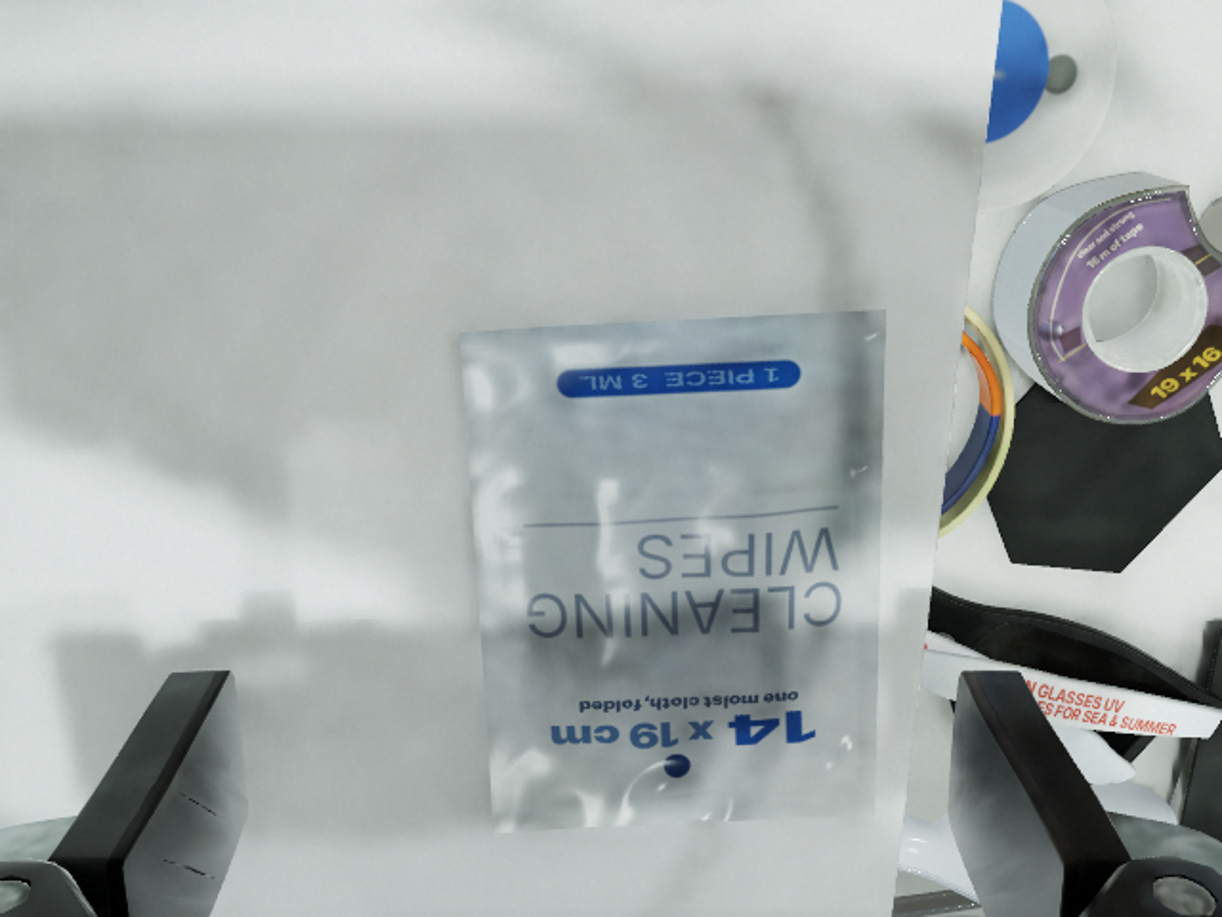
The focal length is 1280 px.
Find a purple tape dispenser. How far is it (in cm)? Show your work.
Pixel: (1100, 211)
Endpoints: (1107, 178), (1107, 422)
Size in the image = 422 - 178 = 244 px
Physical size: about 5.7 cm
Distance = focal length * physical size / size in the image = 1280 * 5.7 / 244 = 29.9 cm
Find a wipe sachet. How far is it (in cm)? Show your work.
Pixel: (627, 650)
Endpoints: (477, 582), (879, 562)
Size in the image = sqrt((879 - 477)^2 + (582 - 562)^2) = 402 px
Physical size: about 5.7 cm
Distance = focal length * physical size / size in the image = 1280 * 5.7 / 402 = 18.1 cm
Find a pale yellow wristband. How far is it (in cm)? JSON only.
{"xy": [986, 339], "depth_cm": 30.8}
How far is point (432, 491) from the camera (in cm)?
17.6
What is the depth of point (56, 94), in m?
0.155
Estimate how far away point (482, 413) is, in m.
0.170
